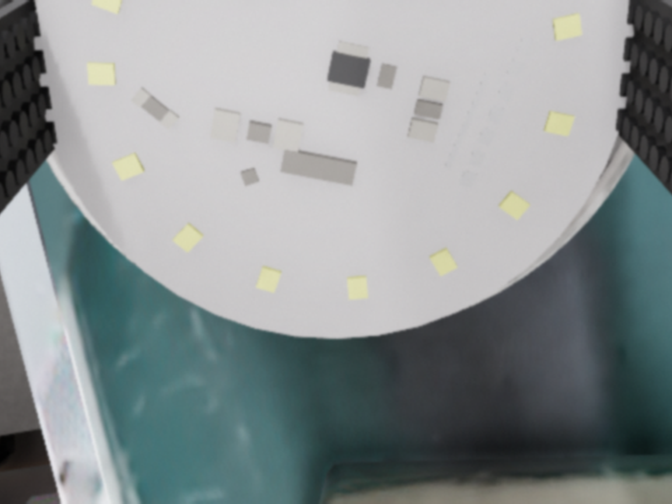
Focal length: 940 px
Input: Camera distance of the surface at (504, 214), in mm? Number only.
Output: 133
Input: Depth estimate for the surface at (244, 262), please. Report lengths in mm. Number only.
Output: 135
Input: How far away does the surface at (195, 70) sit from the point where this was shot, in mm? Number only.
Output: 123
